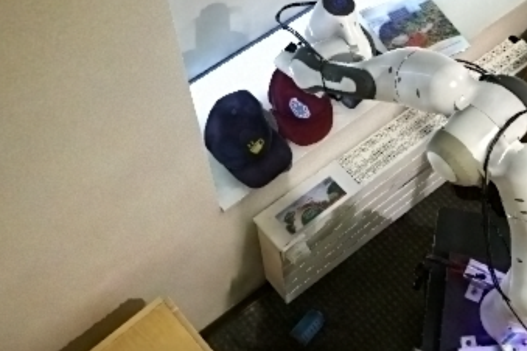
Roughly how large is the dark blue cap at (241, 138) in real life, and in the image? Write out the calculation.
Actual size ~ 26.4 cm
Edge pixels: (216, 101), (271, 181)
Size in pixels = sqrt((271 - 216)**2 + (181 - 101)**2) = 97 px
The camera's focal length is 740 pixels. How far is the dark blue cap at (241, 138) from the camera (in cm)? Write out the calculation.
Distance from the camera = focal length * actual size / size in pixels = 740 * 26.4 / 97 = 201.4 cm
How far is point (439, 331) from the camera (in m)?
1.765
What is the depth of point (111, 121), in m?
1.395
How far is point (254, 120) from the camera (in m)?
1.933
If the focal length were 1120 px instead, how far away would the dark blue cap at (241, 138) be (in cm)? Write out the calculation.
Distance from the camera = focal length * actual size / size in pixels = 1120 * 26.4 / 97 = 304.8 cm
